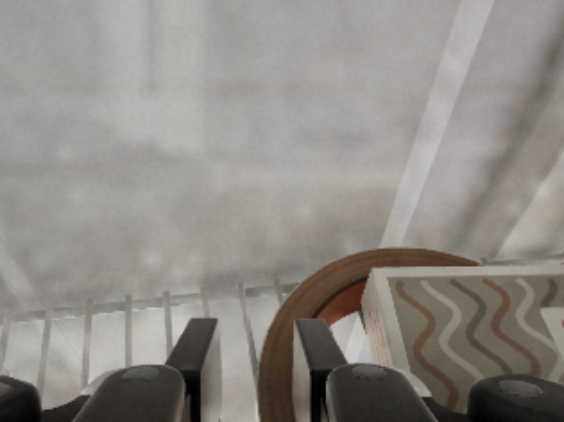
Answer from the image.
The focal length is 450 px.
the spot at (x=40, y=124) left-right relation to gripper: Left.
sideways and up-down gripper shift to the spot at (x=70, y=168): Left by 0.050 m, then up by 0.047 m.
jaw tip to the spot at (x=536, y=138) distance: 0.109 m.
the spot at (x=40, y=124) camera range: 0.110 m.
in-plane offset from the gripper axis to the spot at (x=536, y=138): Right by 0.086 m, then up by 0.057 m.
